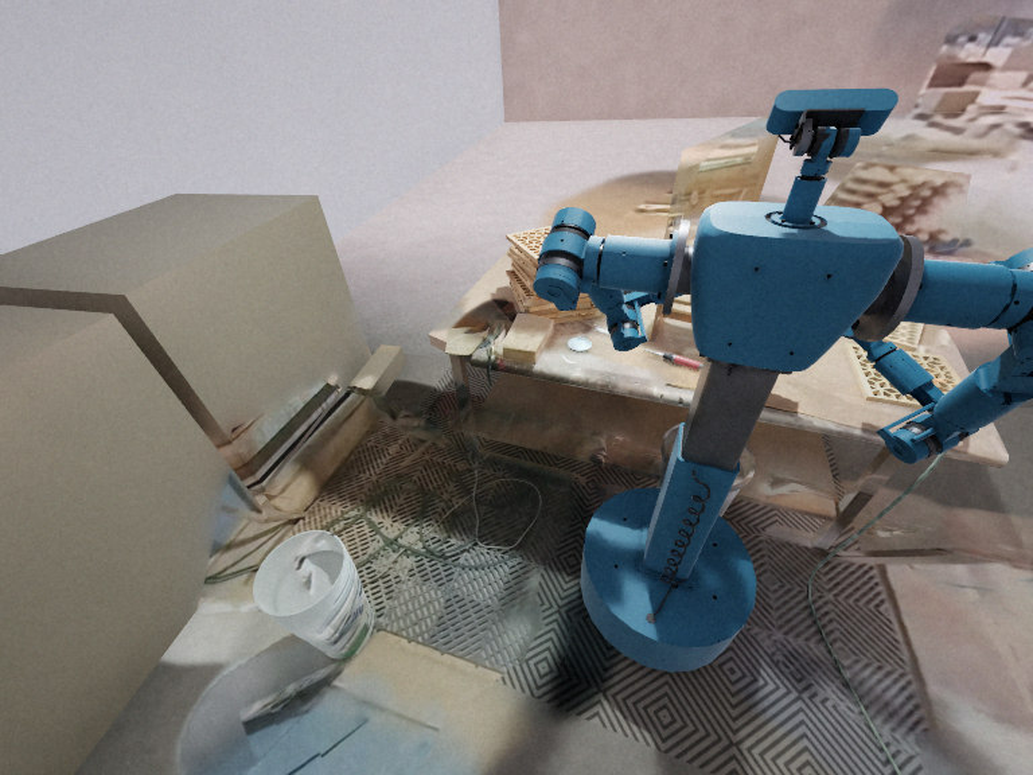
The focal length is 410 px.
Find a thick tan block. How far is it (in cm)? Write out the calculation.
Location: (527, 347)
Edge pixels: (509, 329), (545, 346)
Apparent size = sqrt((545 - 509)^2 + (346 - 329)^2) = 40 px
Physical size ≈ 14.6 cm
Depth = focal length * physical size / apparent size = 410 * 14.6 / 40 = 149.7 cm
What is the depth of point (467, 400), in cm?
186.0
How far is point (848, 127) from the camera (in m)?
0.61
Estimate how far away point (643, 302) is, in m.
1.18
